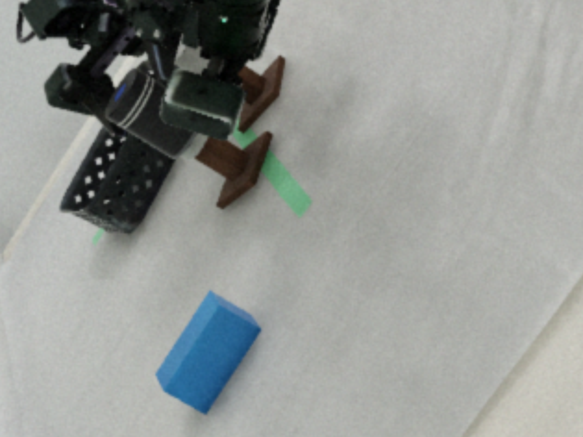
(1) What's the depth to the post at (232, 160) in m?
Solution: 1.49m
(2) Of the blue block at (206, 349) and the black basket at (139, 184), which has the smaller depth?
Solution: The blue block
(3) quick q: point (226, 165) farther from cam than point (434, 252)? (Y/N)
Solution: Y
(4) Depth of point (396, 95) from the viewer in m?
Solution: 1.29m
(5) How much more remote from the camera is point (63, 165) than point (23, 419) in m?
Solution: 0.56m
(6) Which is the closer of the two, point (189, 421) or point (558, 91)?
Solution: Point (558, 91)
